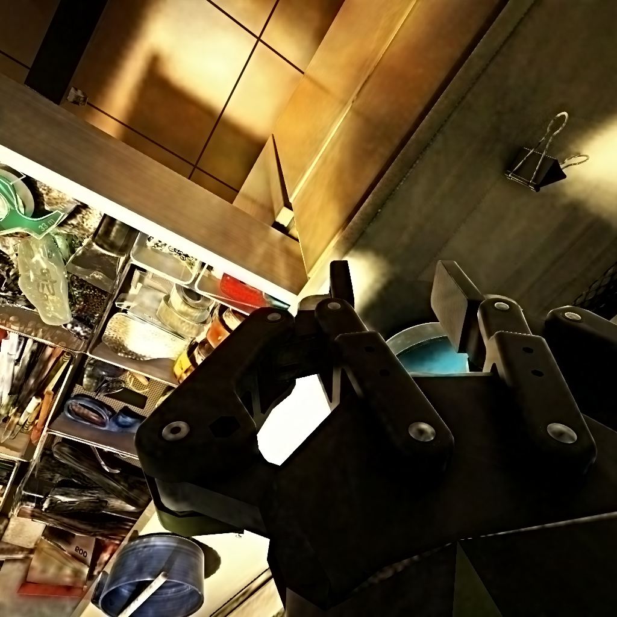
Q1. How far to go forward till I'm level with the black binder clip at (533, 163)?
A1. 104 mm

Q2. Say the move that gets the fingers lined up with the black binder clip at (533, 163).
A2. 105 mm right, 30 mm up

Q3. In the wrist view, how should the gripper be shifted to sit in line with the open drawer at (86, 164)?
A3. 223 mm left, 13 mm up

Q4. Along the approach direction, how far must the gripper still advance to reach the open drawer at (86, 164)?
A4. 202 mm

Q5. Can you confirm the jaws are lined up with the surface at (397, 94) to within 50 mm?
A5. no

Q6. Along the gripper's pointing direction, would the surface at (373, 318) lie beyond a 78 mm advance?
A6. yes

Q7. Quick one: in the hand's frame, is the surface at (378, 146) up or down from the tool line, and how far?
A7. 28 mm up

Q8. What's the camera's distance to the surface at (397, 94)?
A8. 342 mm

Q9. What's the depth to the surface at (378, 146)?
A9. 331 mm

